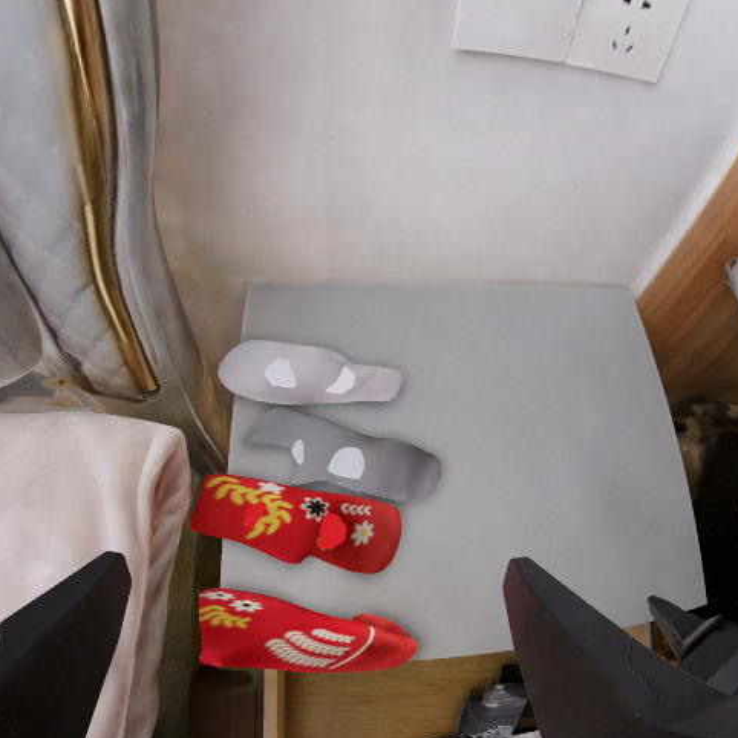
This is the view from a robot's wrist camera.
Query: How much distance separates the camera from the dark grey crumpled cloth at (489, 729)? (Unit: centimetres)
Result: Approx. 36.3 cm
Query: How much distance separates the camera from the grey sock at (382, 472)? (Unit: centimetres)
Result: Approx. 39.4 cm
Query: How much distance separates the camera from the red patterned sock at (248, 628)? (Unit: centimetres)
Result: Approx. 32.8 cm
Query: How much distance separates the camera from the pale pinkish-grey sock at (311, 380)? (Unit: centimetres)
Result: Approx. 42.9 cm
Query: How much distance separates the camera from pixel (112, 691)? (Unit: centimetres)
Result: Approx. 22.7 cm
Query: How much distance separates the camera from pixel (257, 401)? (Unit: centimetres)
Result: Approx. 42.3 cm
